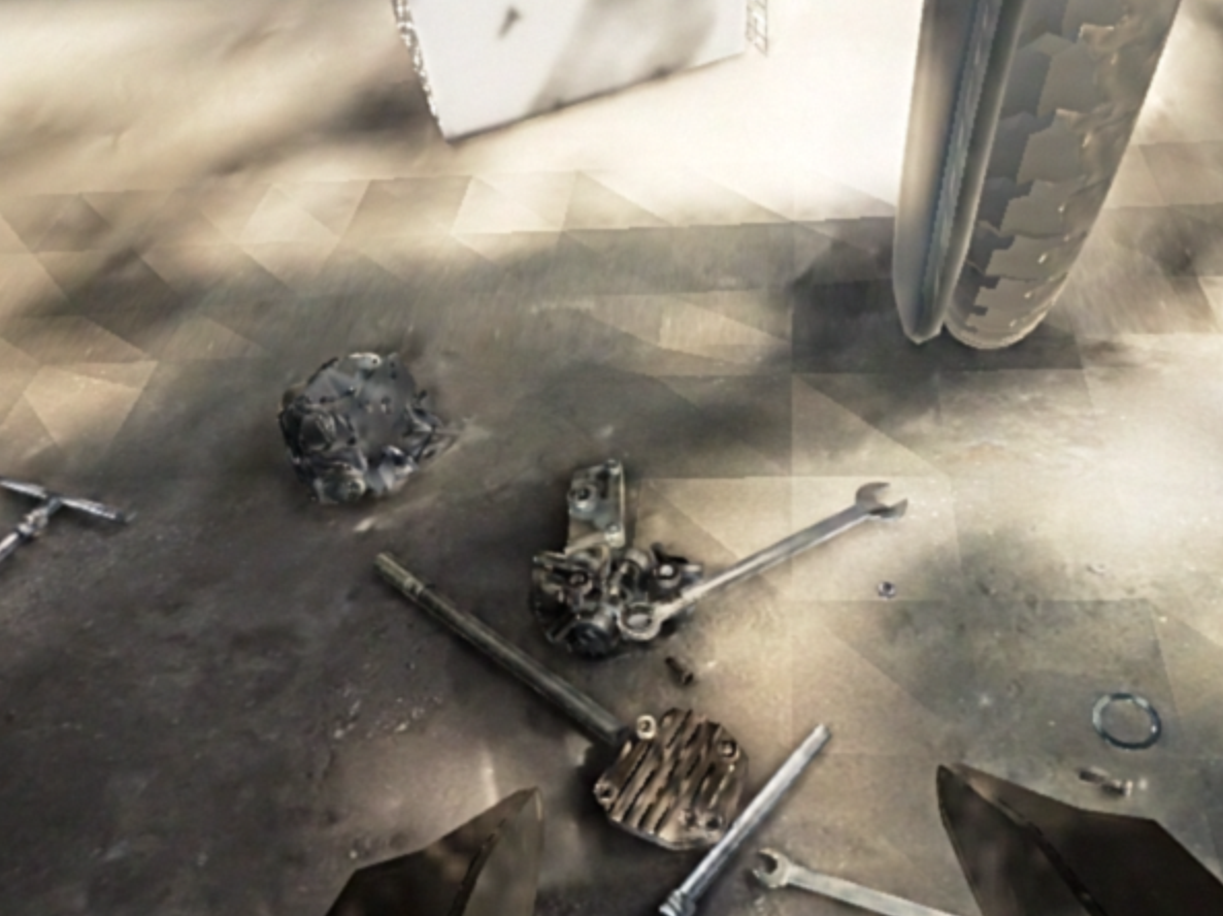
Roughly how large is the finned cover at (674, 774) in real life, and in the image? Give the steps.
True size ~ 8.4 cm
Edge pixels: (648, 839), (698, 716)
Size in pixels = sqrt((698 - 648)**2 + (839 - 716)**2) = 133 px
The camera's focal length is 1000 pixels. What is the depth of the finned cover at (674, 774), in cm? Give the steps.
Distance = focal length * true size / size in pixels = 1000 * 8.4 / 133 = 63.2 cm
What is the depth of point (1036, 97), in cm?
45.2
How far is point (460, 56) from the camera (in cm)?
112.1
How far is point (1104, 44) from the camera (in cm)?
42.5
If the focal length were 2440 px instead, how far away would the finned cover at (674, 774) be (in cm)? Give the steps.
Distance = focal length * true size / size in pixels = 2440 * 8.4 / 133 = 154.1 cm
